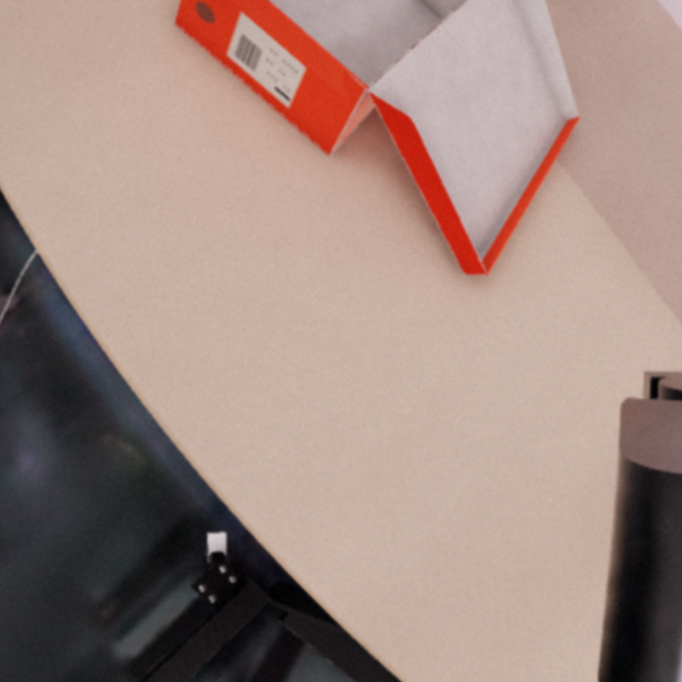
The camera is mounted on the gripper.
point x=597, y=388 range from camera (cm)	49.3
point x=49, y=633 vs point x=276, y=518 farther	point x=49, y=633
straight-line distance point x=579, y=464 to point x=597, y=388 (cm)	6.7
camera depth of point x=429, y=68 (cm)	41.9
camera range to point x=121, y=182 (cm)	39.6
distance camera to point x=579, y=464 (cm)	46.7
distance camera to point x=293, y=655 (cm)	103.6
